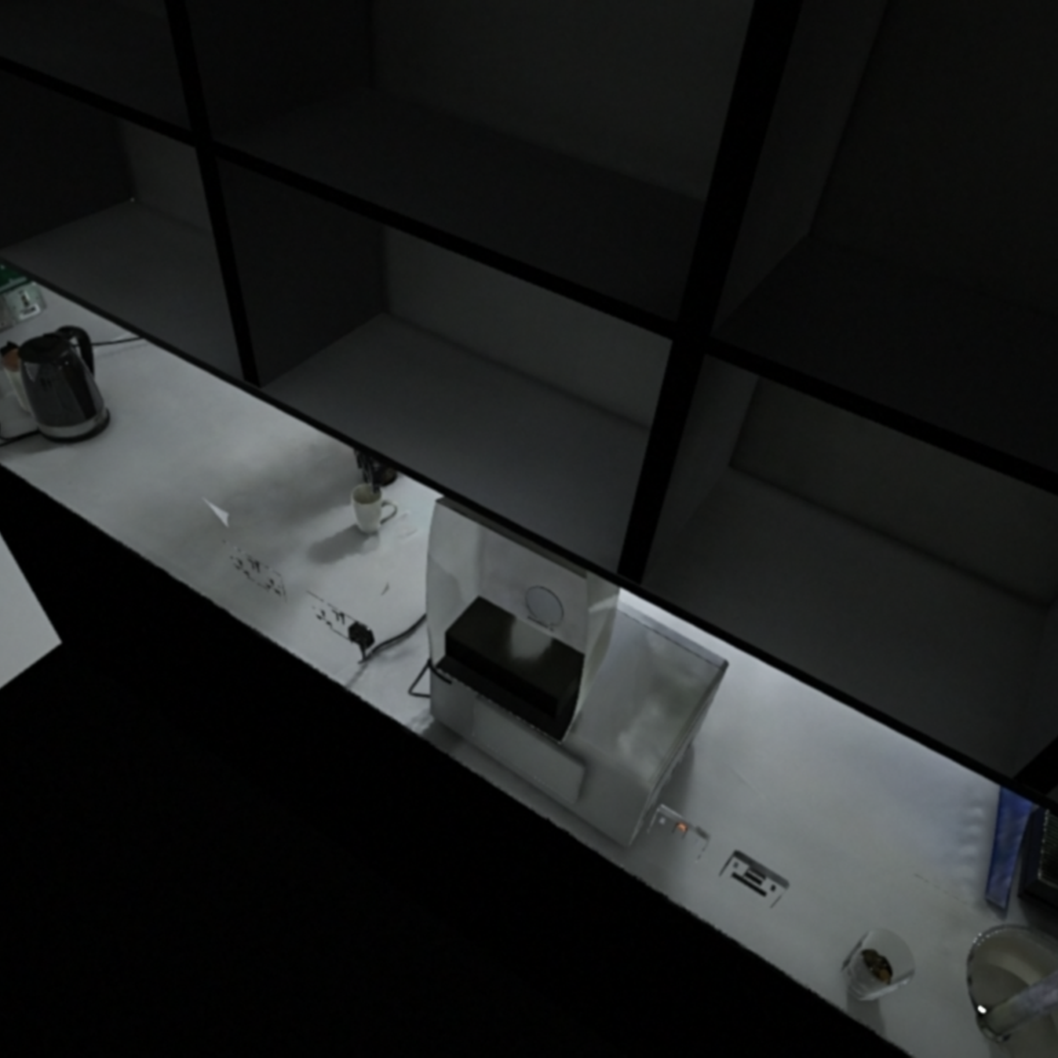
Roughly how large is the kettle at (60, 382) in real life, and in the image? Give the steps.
True span ~ 24.9 cm
Edge pixels: (49, 332), (72, 436)
Apparent span = sqrt((72 - 49)**2 + (436 - 332)**2) = 107 px
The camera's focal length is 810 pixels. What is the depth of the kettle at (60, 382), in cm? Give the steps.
Distance = focal length * true span / apparent span = 810 * 24.9 / 107 = 188.5 cm
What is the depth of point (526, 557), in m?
1.249
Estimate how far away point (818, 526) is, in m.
1.035
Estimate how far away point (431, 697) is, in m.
1.496
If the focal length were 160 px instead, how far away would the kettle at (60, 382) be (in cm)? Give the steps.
Distance = focal length * true span / apparent span = 160 * 24.9 / 107 = 37.2 cm
